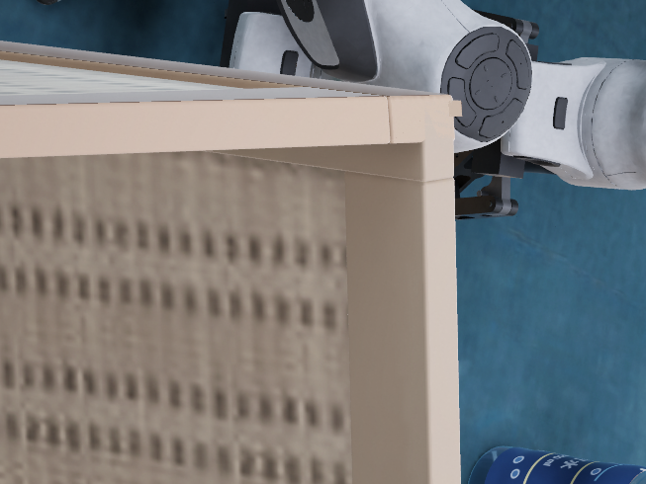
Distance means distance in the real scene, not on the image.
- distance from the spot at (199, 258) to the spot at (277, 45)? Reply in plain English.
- Straight line: 1.07 m.
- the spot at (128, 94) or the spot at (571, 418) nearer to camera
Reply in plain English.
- The spot at (128, 94) is in front.
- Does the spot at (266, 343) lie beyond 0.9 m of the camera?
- Yes
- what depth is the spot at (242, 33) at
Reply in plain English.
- Looks like 2.30 m.
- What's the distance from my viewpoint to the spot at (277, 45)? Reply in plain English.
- Close to 2.30 m.
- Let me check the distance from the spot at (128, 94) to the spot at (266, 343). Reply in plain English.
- Estimated: 0.15 m.
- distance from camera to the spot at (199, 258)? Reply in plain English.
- That's 1.23 m.
